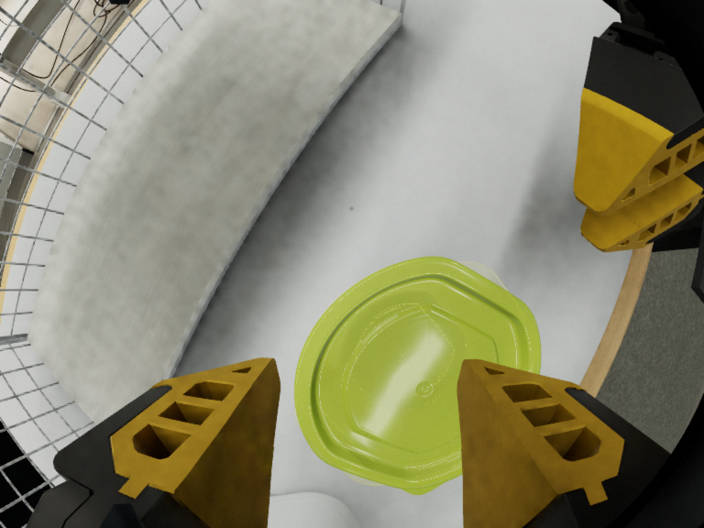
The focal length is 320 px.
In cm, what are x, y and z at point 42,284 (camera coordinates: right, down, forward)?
(-25.7, 1.7, 17.9)

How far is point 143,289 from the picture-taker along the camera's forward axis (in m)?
0.17

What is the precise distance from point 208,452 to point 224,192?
0.16 m

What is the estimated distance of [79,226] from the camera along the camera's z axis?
17.9cm

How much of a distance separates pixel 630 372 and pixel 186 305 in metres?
1.28

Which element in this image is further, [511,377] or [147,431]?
[511,377]

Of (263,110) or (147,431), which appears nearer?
(147,431)

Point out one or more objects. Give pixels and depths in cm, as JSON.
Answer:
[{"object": "white wire rack", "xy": [118, 307], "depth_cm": 17.6}]

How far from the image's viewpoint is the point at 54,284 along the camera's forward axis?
179 mm

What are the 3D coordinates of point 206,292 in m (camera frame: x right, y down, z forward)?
(-0.087, 0.017, 0.178)

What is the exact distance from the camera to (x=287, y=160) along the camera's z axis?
18.0 cm

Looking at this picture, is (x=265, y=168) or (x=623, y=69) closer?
(x=623, y=69)

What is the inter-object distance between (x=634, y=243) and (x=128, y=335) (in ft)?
0.94

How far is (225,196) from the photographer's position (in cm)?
17.6

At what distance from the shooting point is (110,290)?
0.579 feet

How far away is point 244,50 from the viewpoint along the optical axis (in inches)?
7.11

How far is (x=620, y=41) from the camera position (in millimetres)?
79

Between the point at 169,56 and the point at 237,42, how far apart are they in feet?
0.19
